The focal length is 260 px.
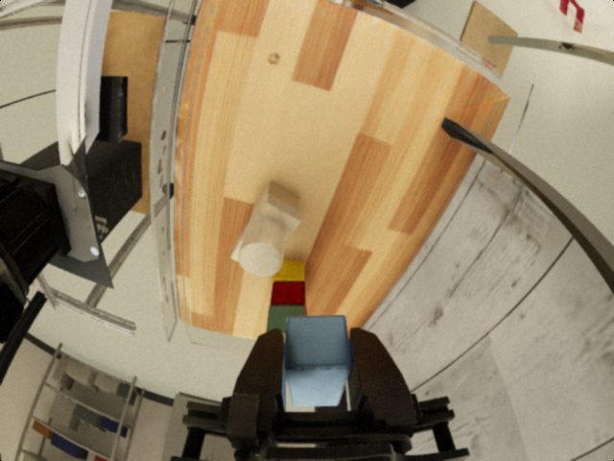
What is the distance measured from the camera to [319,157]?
0.653 feet

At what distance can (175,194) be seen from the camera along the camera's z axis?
0.710 feet

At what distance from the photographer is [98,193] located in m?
0.41

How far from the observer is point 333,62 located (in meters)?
0.16

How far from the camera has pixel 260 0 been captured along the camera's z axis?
12.8cm

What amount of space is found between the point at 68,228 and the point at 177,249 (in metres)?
0.13

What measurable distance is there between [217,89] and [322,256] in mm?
178

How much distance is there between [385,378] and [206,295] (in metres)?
0.26

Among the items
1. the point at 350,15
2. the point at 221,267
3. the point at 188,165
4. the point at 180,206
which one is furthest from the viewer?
the point at 221,267

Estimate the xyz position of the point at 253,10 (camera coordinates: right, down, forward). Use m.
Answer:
(-0.036, -0.149, 0.132)

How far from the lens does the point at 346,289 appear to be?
0.29 meters

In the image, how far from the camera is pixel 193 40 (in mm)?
142

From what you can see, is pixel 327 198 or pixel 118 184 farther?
pixel 118 184

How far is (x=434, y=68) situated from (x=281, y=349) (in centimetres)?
20.5

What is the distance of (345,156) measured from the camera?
198 millimetres

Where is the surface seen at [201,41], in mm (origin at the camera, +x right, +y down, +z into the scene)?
(-74, -133, 143)

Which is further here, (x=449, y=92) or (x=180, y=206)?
(x=180, y=206)
